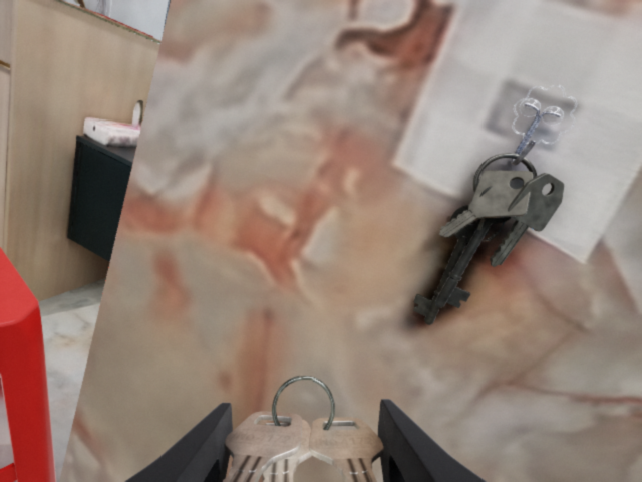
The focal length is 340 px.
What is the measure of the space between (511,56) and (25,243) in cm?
131.0

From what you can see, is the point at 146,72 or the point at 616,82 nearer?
the point at 616,82

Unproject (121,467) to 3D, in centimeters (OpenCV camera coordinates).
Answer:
(-15.6, 17.7, 26.6)

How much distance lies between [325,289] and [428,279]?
0.192 feet

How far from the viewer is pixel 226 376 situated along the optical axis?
0.228m

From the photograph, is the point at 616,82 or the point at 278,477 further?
the point at 616,82

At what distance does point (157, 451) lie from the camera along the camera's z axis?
0.254 metres

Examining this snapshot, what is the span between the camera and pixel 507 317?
0.178m

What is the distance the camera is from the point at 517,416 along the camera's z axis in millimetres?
187

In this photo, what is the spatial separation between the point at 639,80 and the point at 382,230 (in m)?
0.128

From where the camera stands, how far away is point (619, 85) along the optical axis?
15.0 centimetres

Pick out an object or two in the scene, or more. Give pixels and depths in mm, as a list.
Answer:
- tissue pack [102,132]: 1013 mm
- silver keys [272,454]: 90 mm

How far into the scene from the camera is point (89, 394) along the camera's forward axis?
0.857ft

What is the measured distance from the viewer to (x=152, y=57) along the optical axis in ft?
3.776

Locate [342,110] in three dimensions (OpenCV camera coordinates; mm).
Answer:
(11, -69, 180)

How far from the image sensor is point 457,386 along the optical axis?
0.628 ft

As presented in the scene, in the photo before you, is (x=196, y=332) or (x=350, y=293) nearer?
(x=350, y=293)

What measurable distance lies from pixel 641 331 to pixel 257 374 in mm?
209
